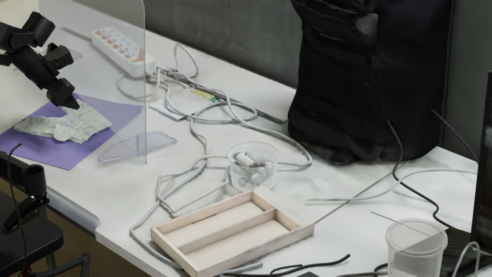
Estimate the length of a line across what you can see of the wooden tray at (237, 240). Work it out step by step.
Real span: about 28.5 cm
Edges: (170, 256), (295, 208)
Apparent span = sqrt((295 - 170)^2 + (256 - 208)^2) = 134 px
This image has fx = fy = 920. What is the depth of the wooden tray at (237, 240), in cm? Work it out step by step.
Depth = focal length * real span / apparent span = 920 * 28.5 / 134 = 195.7 cm
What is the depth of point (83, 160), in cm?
215.9
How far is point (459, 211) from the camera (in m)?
1.93
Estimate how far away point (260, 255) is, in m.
1.81
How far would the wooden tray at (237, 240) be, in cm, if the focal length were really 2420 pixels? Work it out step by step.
Depth = focal length * real span / apparent span = 2420 * 28.5 / 134 = 514.7 cm
